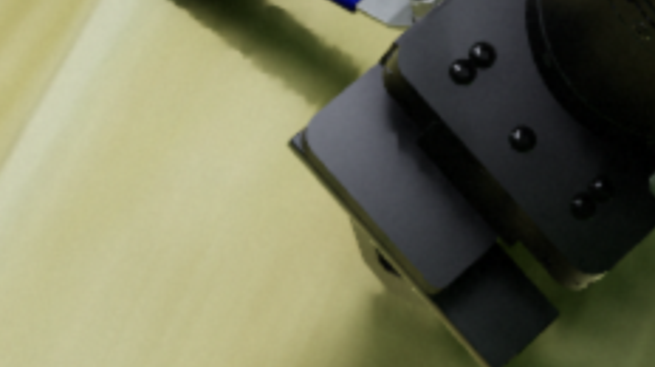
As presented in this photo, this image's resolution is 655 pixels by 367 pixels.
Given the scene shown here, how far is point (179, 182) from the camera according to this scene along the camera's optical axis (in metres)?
0.68

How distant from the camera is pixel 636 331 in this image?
64.4cm

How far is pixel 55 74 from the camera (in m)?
0.70

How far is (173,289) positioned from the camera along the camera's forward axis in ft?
2.16

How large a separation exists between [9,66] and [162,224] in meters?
0.07

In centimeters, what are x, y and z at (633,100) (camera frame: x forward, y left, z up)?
(53.2, -6.3, 1.7)

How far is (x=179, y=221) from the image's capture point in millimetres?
670

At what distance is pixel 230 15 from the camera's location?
707 millimetres

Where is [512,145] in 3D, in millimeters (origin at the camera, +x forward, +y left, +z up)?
(550, -39, 8)

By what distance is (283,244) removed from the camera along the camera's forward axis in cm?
66.4

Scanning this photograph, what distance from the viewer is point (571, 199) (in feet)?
1.80

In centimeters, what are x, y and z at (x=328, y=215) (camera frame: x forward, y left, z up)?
(66.8, 0.0, -0.8)

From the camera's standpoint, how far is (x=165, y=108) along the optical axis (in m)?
0.69
